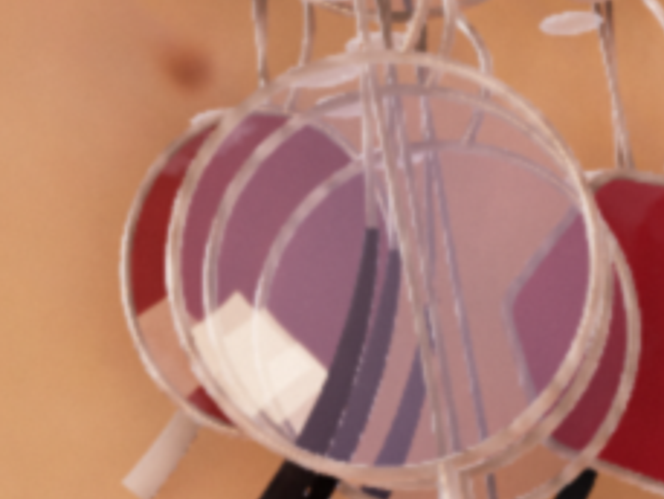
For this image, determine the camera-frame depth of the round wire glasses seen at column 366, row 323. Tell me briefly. Estimated at 156 mm.
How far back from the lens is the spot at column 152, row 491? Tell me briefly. Close to 196 mm.
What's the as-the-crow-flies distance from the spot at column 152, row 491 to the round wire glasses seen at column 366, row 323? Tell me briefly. 55 mm or so.
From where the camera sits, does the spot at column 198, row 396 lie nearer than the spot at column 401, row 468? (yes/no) no
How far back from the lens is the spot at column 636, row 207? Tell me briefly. Close to 195 mm.
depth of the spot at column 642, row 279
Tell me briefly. Estimated at 192 mm.
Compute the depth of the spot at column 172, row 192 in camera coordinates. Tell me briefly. 195 mm from the camera.
